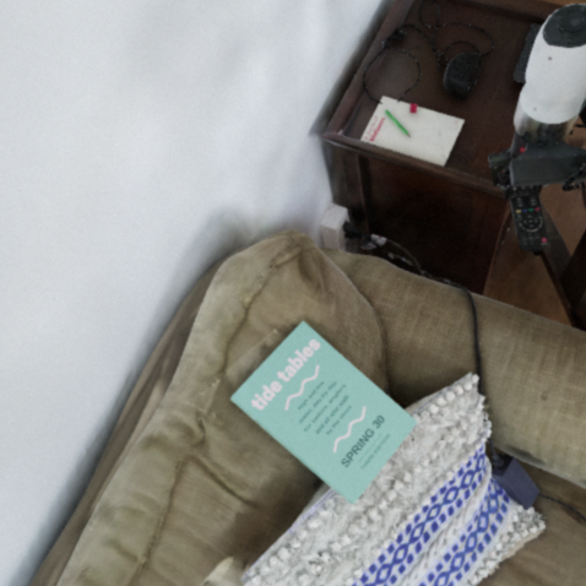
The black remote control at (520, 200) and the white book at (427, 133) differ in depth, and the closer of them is the black remote control.
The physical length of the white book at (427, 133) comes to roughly 7 inches.
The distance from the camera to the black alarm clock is 49 inches.
